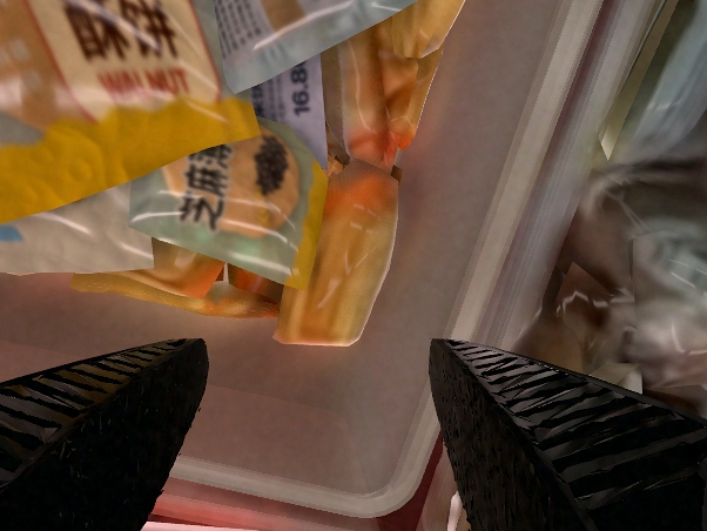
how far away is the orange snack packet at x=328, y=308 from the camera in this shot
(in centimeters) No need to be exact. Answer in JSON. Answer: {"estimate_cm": 24}
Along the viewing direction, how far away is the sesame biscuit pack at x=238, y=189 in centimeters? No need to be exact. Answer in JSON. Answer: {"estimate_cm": 21}
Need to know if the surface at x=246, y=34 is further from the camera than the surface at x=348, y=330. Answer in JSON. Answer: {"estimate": false}
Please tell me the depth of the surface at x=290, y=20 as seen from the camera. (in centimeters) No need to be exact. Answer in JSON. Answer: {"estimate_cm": 18}
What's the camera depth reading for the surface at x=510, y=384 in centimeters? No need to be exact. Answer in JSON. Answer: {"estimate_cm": 7}
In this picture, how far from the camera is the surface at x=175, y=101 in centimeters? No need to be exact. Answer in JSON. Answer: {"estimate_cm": 19}
